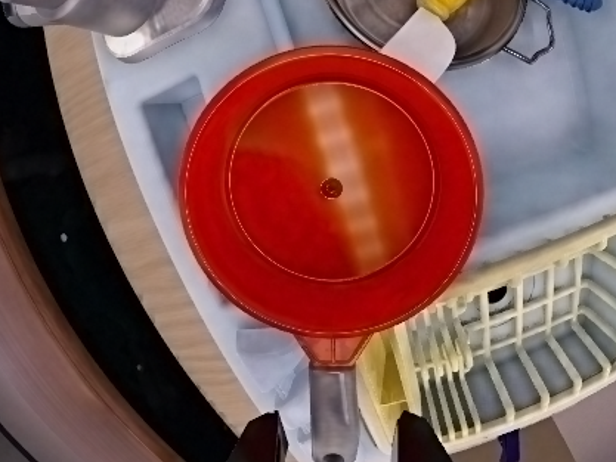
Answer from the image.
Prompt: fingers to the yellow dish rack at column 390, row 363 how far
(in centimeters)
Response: roughly 8.6 centimeters

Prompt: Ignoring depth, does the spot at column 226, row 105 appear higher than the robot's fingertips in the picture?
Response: yes

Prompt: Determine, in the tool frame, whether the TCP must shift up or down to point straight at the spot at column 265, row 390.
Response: down

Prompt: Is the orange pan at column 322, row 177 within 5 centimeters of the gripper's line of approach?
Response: no

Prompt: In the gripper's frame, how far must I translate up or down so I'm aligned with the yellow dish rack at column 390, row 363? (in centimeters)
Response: 3.3 centimeters down

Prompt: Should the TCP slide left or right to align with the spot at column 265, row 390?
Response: left

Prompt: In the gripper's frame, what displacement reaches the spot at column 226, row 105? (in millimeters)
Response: 33 millimeters to the left / 106 millimeters up / 19 millimeters forward

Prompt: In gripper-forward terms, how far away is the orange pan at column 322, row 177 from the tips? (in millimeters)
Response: roughly 43 millimeters

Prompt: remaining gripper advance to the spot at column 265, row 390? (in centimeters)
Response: roughly 3.2 centimeters

